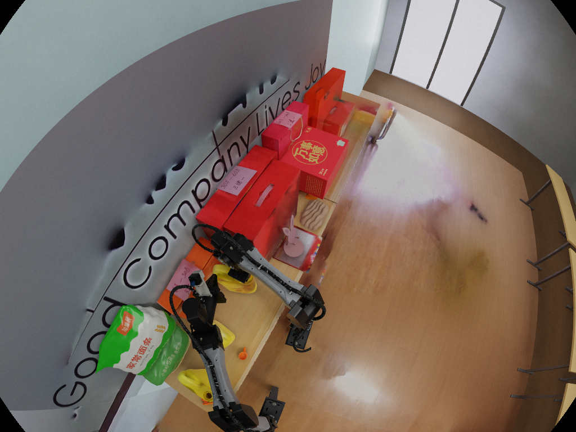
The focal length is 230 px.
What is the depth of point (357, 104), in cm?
175.6
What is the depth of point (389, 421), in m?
1.131
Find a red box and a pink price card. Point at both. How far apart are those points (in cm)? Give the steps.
Red box: at (310, 149), depth ≈ 110.9 cm
Pink price card: at (233, 178), depth ≈ 84.9 cm
Offset in the image plane ≈ 36.4 cm
Depth offset = 110.9 − 84.9 = 26.0 cm
Straight-line distance = √(offset in the image plane² + depth offset²) = √(36.4² + 26.0²) = 44.7 cm
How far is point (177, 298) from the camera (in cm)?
73.7
